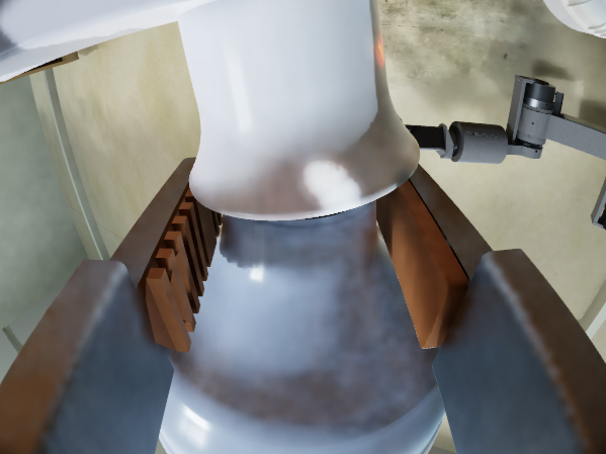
Which sits further from the lens, the surface at (213, 245) or the surface at (490, 70)?
the surface at (490, 70)
What distance separates the surface at (251, 446) from the camera (inches)?
2.0 inches
between the surface at (143, 172) and the surface at (489, 127) which is further from camera
the surface at (143, 172)
At what distance from the camera does the surface at (441, 18) appear (inches)?
22.3 inches
How far from the camera would you say the surface at (442, 132) is (inches)?
20.5 inches
